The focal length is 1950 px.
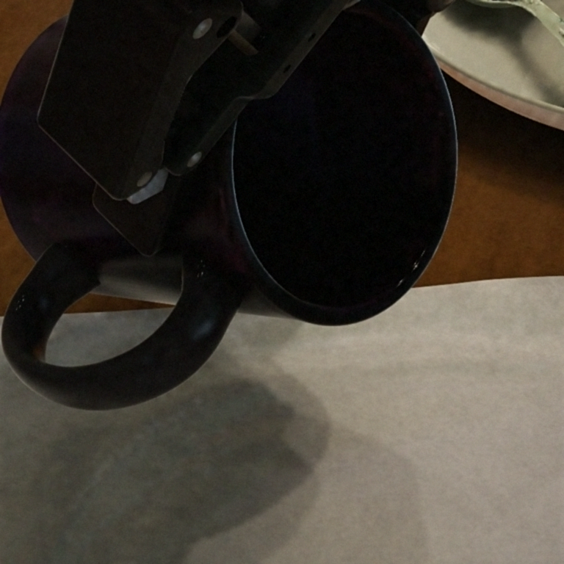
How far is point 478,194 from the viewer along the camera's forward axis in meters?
0.645

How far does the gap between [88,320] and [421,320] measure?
0.101 meters

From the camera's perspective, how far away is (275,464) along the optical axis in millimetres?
548

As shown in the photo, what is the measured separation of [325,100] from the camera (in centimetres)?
53.4

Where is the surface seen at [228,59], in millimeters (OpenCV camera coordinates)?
(-12, -49, 433)

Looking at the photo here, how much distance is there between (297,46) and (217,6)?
0.134ft

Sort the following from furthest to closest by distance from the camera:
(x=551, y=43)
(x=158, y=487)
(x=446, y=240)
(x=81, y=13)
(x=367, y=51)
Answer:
1. (x=551, y=43)
2. (x=446, y=240)
3. (x=158, y=487)
4. (x=367, y=51)
5. (x=81, y=13)

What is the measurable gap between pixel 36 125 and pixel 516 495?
168mm

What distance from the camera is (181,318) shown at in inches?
18.36

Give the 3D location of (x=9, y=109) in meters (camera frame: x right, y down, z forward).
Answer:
(-0.073, -0.046, 0.520)

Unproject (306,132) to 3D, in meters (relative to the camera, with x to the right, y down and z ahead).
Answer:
(0.007, -0.042, 0.544)

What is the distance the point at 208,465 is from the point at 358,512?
45mm

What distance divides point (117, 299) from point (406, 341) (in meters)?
0.090

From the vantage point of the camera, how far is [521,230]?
631 mm

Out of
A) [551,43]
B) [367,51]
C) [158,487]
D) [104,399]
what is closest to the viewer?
[104,399]

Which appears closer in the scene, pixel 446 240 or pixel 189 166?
pixel 189 166

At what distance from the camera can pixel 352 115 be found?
52.9 centimetres

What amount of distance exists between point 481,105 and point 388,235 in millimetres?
179

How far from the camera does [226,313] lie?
47.4 cm

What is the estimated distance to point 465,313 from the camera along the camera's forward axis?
595 millimetres

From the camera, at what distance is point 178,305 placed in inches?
18.43

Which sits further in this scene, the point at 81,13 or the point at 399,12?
the point at 399,12

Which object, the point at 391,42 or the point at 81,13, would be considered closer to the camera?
the point at 81,13
